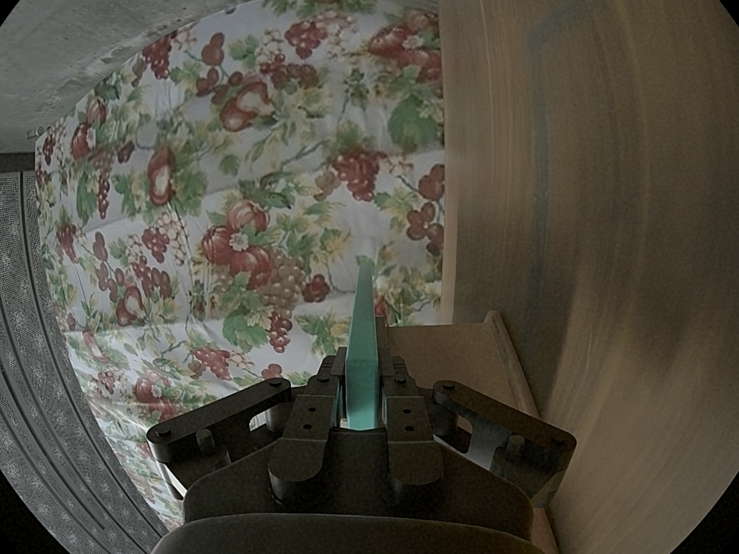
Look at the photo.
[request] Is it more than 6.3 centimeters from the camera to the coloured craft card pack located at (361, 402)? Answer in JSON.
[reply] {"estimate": true}
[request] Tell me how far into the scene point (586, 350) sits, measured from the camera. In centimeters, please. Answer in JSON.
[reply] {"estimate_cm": 13.4}
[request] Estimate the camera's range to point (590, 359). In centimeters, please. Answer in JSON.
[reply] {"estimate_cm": 13.0}
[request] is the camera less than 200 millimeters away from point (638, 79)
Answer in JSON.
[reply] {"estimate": true}
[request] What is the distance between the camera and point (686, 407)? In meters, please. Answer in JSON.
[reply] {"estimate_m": 0.064}
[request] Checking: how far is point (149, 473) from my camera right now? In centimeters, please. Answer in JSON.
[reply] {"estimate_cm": 58.6}
